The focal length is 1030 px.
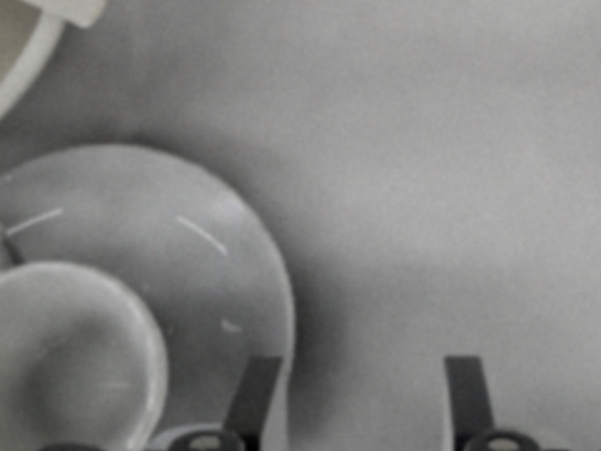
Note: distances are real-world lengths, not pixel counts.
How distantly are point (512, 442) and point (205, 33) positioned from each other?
0.239 metres

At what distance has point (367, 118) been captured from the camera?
0.355 metres

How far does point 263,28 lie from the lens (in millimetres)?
363

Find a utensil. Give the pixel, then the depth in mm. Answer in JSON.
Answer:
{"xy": [86, 13], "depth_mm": 292}

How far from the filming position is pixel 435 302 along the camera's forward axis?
1.124 feet

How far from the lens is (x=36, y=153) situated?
1.182 ft

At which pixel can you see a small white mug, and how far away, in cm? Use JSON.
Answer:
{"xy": [103, 340], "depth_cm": 33.6}

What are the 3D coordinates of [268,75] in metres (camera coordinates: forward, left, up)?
(0.360, 0.011, 0.053)

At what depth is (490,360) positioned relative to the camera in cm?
33.8

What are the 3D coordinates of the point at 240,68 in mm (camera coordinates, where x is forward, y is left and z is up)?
(361, 21, 55)

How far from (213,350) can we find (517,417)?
101 mm

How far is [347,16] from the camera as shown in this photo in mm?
362

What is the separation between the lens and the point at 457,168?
0.350m

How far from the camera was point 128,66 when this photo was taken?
14.33 inches

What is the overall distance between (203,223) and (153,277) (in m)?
0.024
